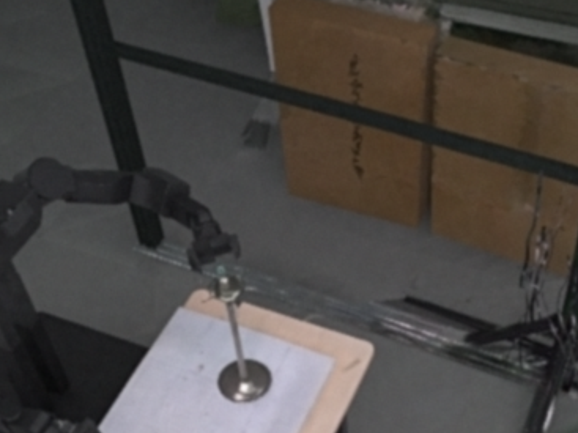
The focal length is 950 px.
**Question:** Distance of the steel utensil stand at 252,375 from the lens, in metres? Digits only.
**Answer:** 2.60

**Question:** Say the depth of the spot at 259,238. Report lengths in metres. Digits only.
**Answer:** 3.84

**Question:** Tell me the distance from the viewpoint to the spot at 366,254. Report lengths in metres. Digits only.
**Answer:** 3.73

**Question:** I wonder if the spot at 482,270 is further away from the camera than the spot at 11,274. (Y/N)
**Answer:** Y

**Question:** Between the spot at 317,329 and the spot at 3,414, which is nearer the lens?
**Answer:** spot at 3,414

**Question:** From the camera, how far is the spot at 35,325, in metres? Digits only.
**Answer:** 2.86

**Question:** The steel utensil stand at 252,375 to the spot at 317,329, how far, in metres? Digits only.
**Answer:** 0.26

